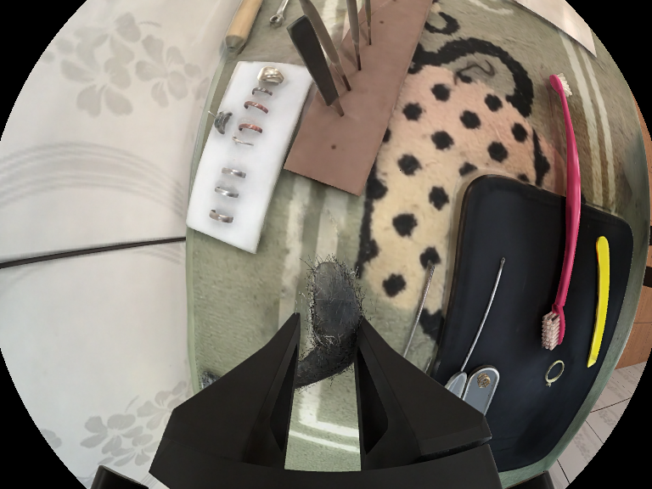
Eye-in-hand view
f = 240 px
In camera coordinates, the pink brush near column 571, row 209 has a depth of 4.1 inches.
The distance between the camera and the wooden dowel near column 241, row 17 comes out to 5.9 inches.
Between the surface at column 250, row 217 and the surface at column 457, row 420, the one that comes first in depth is the surface at column 457, row 420.
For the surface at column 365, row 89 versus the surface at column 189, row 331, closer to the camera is the surface at column 365, row 89.
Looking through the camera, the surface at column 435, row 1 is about 4.9 inches away.
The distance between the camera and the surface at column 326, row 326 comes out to 3.6 inches.
